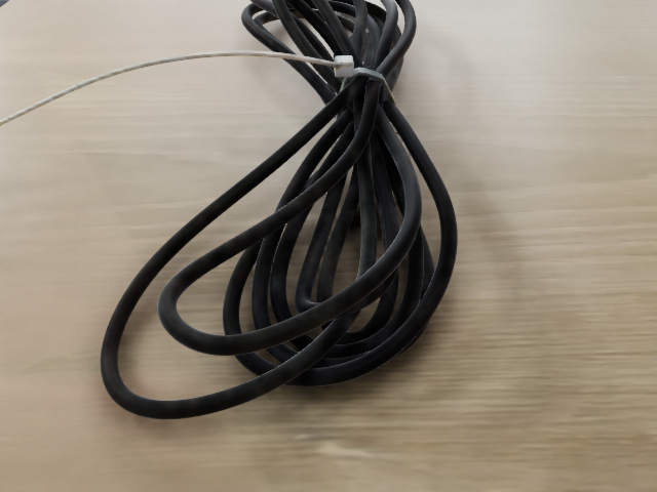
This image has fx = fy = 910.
Taking depth into account, point 147,460 and point 28,119 are 21 cm apart.
For point 174,432 versus point 509,186, closer to the camera is point 174,432.
Taking depth into account, point 174,432 and point 631,270 are 16 cm apart.
